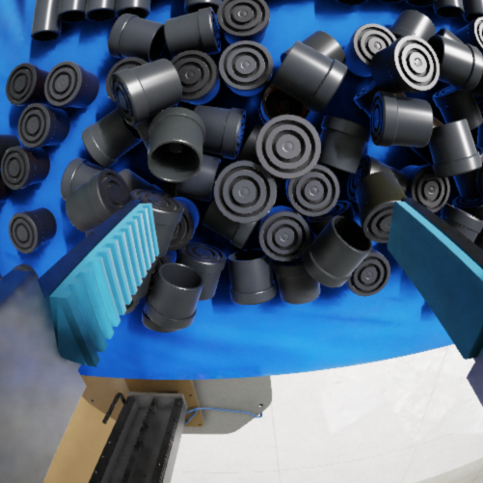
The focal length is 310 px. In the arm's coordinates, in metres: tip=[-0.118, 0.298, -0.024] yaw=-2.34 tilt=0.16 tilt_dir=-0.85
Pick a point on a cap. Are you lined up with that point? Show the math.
Cap: at (35, 233)
Going straight down, the gripper lands at: (266, 192)
Error right in the picture ≈ -0.171 m
Error up in the picture ≈ -0.026 m
Picture right, in the arm's axes = (cos(yaw), sin(yaw)) = (cos(-2.34), sin(-2.34)) = (-0.696, -0.718)
Picture up, in the arm's axes = (-sin(yaw), cos(yaw)) = (0.718, -0.696)
Move = error right × picture right + error up × picture up = -0.171 × (-0.696, -0.718) + (-0.026) × (0.718, -0.696) = (0.100, 0.141) m
New position = tip + move = (-0.118, 0.298) + (0.100, 0.141) = (-0.018, 0.439) m
Length of the move = √(0.100² + 0.141²) = 0.173 m
Lined up (within 0.02 m)? 0.173 ≥ 0.02, so no
